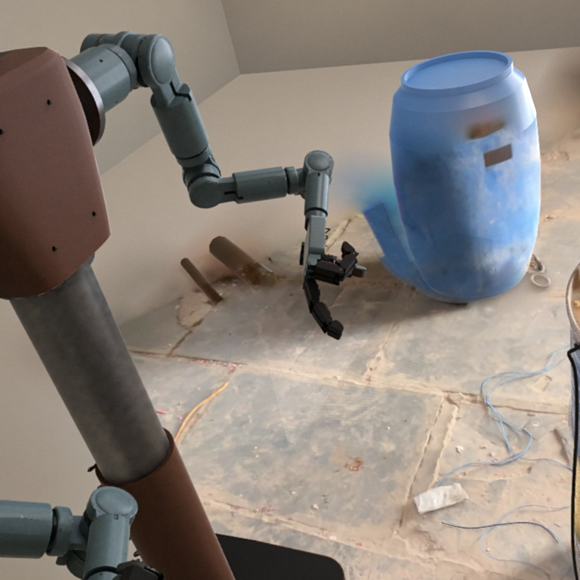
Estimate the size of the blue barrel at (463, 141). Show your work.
Actual span ≈ 99.7 cm
Edge pixels: (455, 52), (479, 298)
Span in pixels = √((479 − 455)² + (298 − 52)²) = 247 px
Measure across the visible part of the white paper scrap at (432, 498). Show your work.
Actual span ≈ 14.6 cm
Edge pixels: (415, 504), (461, 490)
Span in pixels = √((461 − 415)² + (504 − 490)²) = 48 px
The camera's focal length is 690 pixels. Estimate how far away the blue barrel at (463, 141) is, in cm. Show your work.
Distance = focal length × actual span / span in pixels = 690 × 99.7 / 247 = 278.5 cm
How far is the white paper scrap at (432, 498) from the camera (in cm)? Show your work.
Distance = focal length × actual span / span in pixels = 690 × 14.6 / 48 = 209.9 cm
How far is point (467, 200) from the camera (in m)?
2.59
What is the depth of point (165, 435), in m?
1.33
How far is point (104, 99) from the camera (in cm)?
115.0
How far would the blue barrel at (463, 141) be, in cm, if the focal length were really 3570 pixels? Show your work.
Distance = focal length × actual span / span in pixels = 3570 × 99.7 / 247 = 1441.0 cm
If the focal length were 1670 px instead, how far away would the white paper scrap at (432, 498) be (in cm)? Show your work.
Distance = focal length × actual span / span in pixels = 1670 × 14.6 / 48 = 508.0 cm
